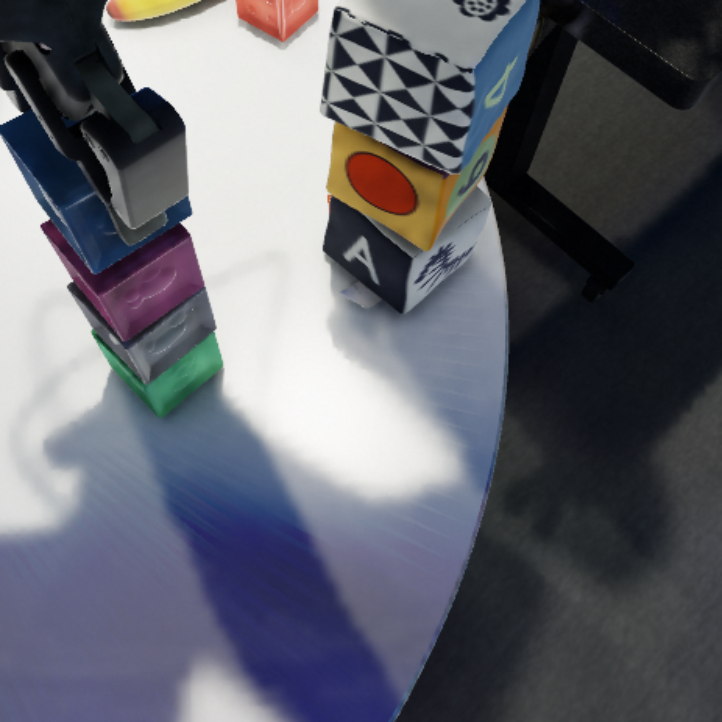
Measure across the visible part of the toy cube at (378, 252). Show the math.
True size ~ 10.6 cm
Opposite edges: (327, 255), (473, 247)
Size in the image = sqrt((473 - 327)**2 + (255 - 247)**2) = 146 px
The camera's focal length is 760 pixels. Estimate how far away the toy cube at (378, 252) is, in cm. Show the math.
Depth = focal length * true size / size in the image = 760 * 10.6 / 146 = 55.2 cm
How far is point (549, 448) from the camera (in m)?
1.267
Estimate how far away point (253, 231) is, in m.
0.571
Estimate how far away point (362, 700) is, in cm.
41.8
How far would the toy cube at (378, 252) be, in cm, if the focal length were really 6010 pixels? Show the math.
Depth = focal length * true size / size in the image = 6010 * 10.6 / 146 = 436.3 cm
